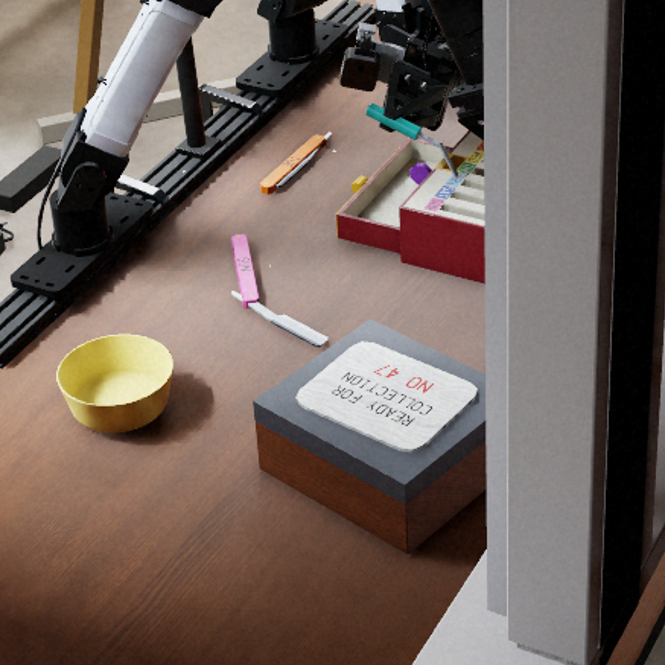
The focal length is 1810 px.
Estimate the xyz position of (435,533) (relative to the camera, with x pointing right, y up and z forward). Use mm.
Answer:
(96, -185, 1701)

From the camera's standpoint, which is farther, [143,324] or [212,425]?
[143,324]

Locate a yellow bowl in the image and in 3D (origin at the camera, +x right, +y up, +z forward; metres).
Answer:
(85, 379), at (-0.257, -0.049, 1.895)

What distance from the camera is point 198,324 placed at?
1985mm

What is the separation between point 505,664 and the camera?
1.05 metres

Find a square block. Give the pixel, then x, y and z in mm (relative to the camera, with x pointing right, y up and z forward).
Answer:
(426, 483), at (85, -135, 1654)

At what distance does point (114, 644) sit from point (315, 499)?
0.807ft

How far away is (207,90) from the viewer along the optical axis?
7.651 feet

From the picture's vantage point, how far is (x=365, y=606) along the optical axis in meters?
1.63

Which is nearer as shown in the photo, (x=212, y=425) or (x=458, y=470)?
(x=458, y=470)

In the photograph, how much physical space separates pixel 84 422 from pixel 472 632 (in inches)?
32.96

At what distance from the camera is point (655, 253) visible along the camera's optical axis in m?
0.96

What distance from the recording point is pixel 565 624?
40.52 inches

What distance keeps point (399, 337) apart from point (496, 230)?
2.898ft

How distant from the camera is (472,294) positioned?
2.01 metres

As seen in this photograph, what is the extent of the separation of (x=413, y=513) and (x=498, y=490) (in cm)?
63.5

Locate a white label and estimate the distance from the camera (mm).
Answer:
(378, 373), 1752 mm

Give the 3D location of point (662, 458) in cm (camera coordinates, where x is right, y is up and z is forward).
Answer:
(21.4, -8.1, 118.5)

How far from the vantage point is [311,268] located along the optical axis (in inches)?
81.20

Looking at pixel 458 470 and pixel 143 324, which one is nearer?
pixel 458 470
